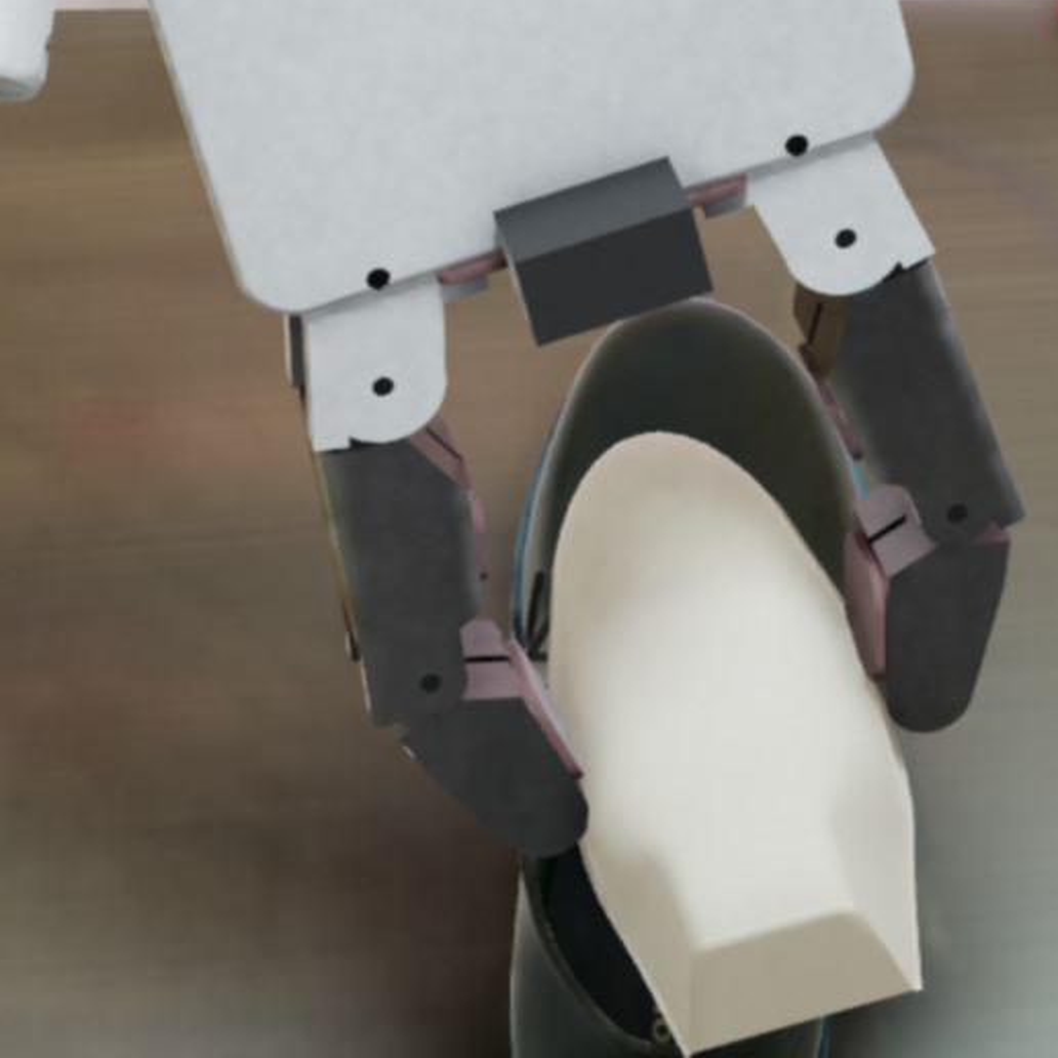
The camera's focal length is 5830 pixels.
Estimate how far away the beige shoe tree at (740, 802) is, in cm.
141.2
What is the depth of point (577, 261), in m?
1.247
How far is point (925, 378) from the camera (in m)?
1.313
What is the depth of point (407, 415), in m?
1.288
